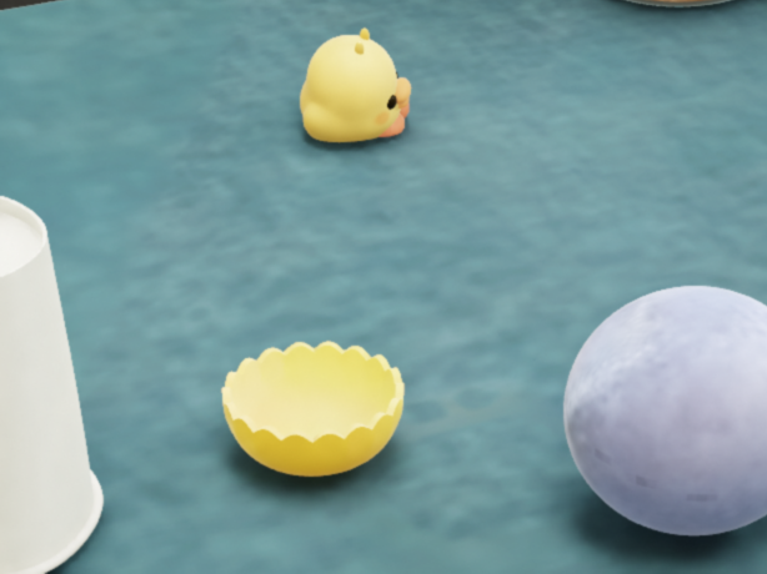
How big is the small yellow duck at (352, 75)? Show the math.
True size ≈ 3.3 cm
Endpoints: (346, 34), (362, 140)
Size in the image = √((362 - 346)² + (140 - 34)²) = 107 px
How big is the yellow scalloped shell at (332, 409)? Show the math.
True size ≈ 4.5 cm
Endpoints: (223, 409), (401, 409)
Size in the image = 401 - 223 = 178 px
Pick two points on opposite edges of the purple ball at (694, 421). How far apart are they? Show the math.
True size ≈ 6.1 cm
Endpoints: (694, 286), (694, 535)
Size in the image = 535 - 286 = 249 px
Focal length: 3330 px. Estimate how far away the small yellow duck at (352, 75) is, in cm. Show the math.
Distance from the camera = focal length × true size / size in the image = 3330 × 3.3 / 107 = 102.7 cm
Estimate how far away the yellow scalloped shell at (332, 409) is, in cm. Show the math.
Distance from the camera = focal length × true size / size in the image = 3330 × 4.5 / 178 = 84.2 cm
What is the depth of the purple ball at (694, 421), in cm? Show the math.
Distance from the camera = focal length × true size / size in the image = 3330 × 6.1 / 249 = 81.6 cm
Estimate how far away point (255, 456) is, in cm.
84.9
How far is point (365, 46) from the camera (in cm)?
101.6
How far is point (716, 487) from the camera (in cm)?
79.9
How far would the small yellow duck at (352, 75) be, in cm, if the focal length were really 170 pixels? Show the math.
Distance from the camera = focal length × true size / size in the image = 170 × 3.3 / 107 = 5.2 cm
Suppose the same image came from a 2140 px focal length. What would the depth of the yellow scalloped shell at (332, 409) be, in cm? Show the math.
Distance from the camera = focal length × true size / size in the image = 2140 × 4.5 / 178 = 54.1 cm
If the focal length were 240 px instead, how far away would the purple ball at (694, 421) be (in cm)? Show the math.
Distance from the camera = focal length × true size / size in the image = 240 × 6.1 / 249 = 5.9 cm
